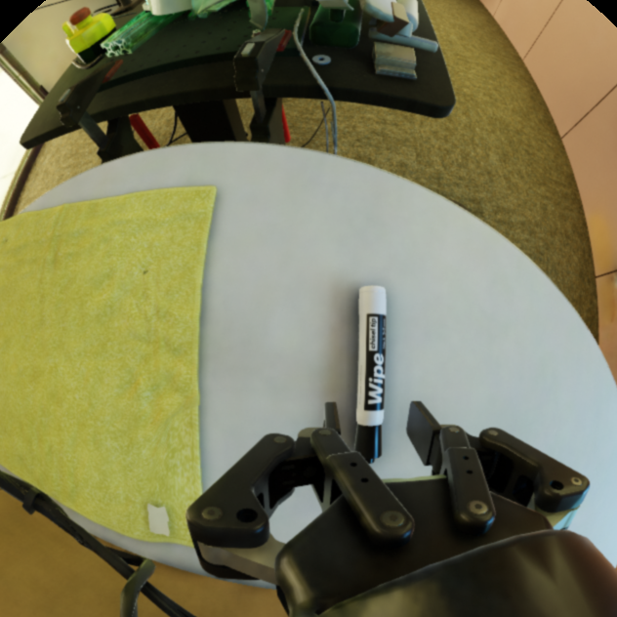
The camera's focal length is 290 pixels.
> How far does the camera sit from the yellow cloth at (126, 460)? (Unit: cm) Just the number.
18.6
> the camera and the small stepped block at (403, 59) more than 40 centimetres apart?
Nope
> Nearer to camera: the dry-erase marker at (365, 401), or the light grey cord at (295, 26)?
dry-erase marker
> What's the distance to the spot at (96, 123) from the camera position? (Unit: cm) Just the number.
25.1
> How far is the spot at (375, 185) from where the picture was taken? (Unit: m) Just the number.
0.225
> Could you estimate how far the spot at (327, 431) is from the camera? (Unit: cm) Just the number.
11.3
